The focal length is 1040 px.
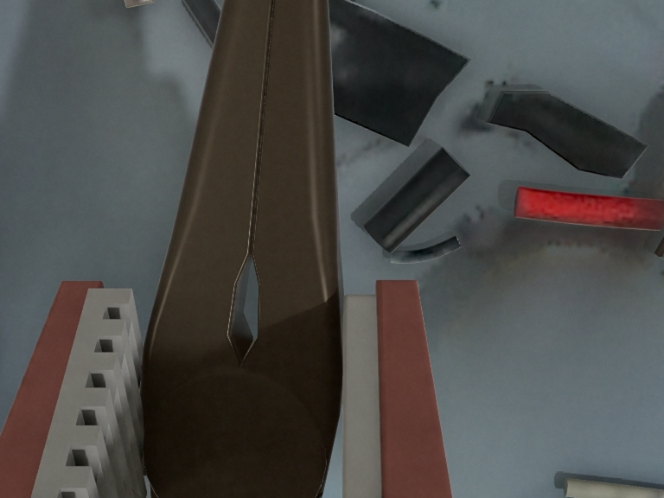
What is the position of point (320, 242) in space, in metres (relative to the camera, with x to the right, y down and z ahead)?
(-0.001, -0.001, 0.096)

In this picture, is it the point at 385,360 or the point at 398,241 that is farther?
the point at 398,241

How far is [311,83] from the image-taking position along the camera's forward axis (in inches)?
3.71

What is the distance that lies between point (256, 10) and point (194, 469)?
0.044 meters

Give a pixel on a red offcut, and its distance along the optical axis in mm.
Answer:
(635, 207), 146 mm

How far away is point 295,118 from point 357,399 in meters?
0.026

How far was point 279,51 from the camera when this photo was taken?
94mm

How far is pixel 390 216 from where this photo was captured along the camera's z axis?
14.7 centimetres

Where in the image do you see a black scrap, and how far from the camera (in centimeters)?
[552,129], 14.5 centimeters

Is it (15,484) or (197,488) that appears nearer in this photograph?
(15,484)

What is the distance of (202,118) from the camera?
0.315 feet

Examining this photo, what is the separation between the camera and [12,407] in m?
0.086

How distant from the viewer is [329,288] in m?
0.097

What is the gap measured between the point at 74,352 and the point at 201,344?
0.52 inches

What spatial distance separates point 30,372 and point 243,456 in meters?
0.023

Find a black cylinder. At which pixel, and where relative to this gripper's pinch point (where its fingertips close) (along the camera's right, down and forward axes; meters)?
(444, 175), offset (0.024, -0.021, 0.042)

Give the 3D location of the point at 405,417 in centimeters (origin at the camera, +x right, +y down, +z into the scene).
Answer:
(0.6, 1.4, 8.4)

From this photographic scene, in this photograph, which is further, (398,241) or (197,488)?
(398,241)

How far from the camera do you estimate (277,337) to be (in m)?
0.098

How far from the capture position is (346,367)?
8.9 centimetres
